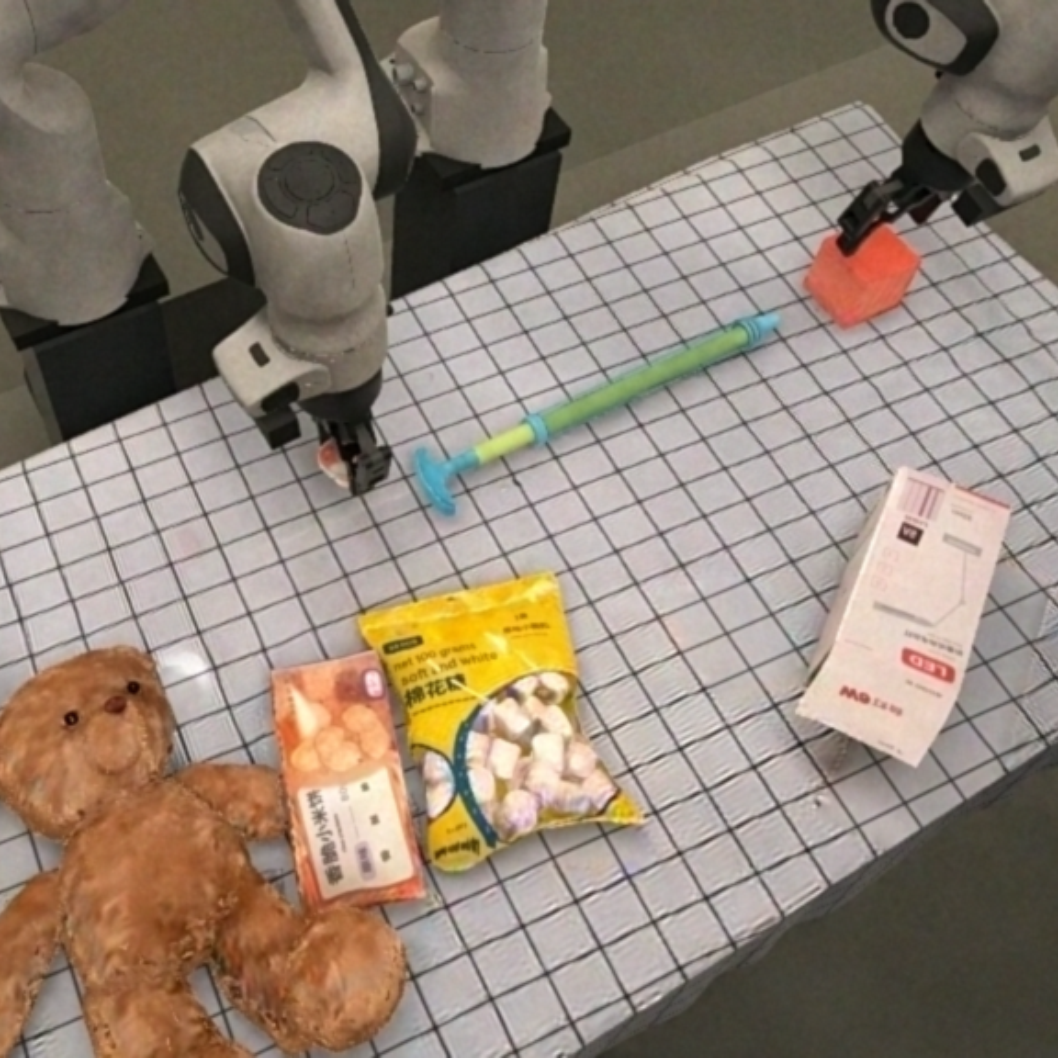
I'm about to grab the white light bulb box at [904, 636]. How wide is it? Answer in a sentence.
Edge to edge, the white light bulb box at [904, 636] spans 12.5 centimetres.

How far into the scene is the brown teddy bear, counting from the camera? Answer in a sentence.
The camera is separated from the brown teddy bear by 92.1 centimetres.

Estimate the distance from the camera to the white light bulb box at [904, 636]. Answer in a sentence.
Measured from the camera, the white light bulb box at [904, 636] is 102.5 centimetres away.

Distance of the orange red cube at [882, 267] relative to the white light bulb box at [904, 636]? Answer in a sentence.
As the crow flies, the white light bulb box at [904, 636] to the orange red cube at [882, 267] is 42.9 centimetres.

